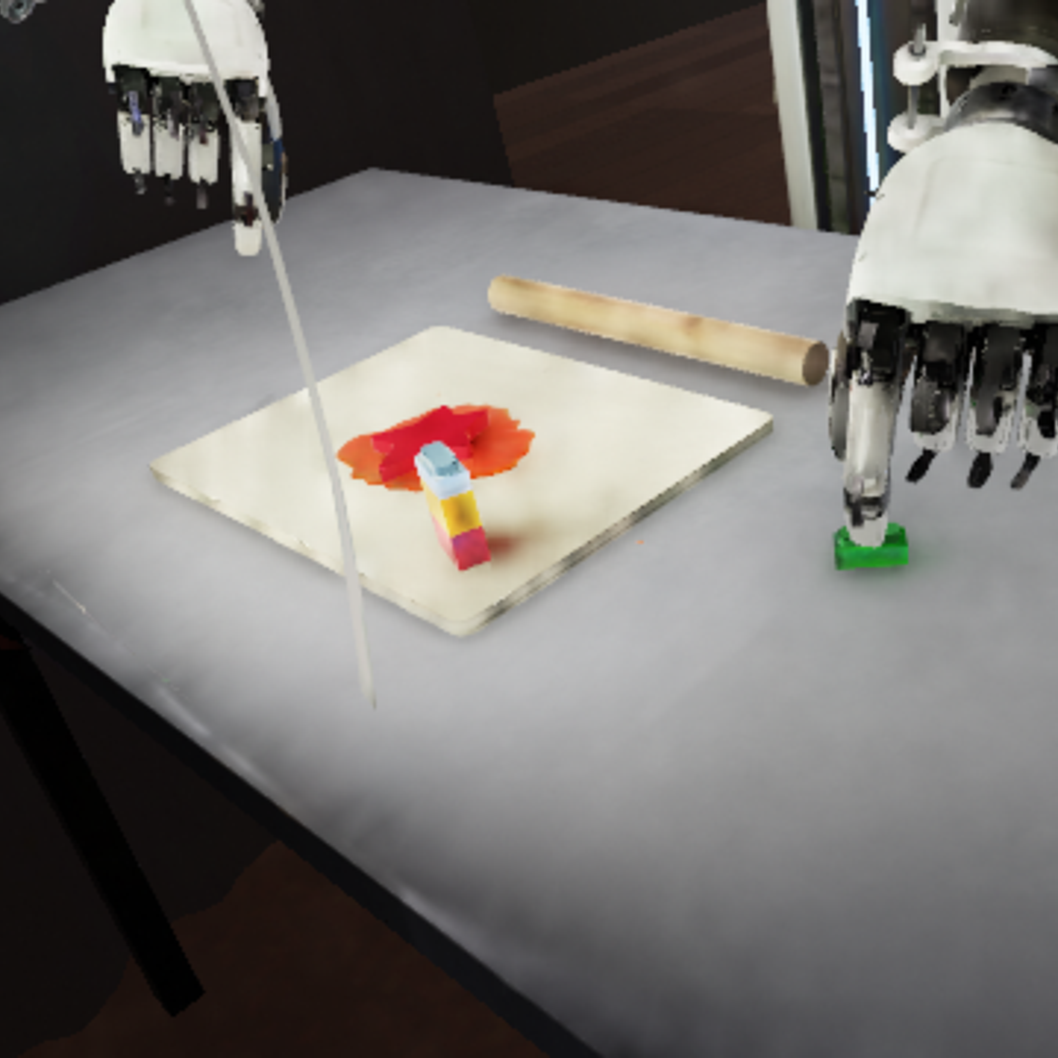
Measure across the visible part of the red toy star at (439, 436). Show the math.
Actual size ~ 6.1 cm
Edge pixels: (383, 452), (490, 423)
Apparent size = sqrt((490 - 383)**2 + (452 - 423)**2) = 111 px
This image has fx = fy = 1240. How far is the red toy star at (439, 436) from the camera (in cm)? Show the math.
Depth = focal length * actual size / apparent size = 1240 * 6.1 / 111 = 68.1 cm
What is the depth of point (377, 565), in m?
0.593
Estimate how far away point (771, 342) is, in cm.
71.0
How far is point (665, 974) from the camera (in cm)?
37.9
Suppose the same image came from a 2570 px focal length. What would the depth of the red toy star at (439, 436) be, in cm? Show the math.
Depth = focal length * actual size / apparent size = 2570 * 6.1 / 111 = 141.2 cm
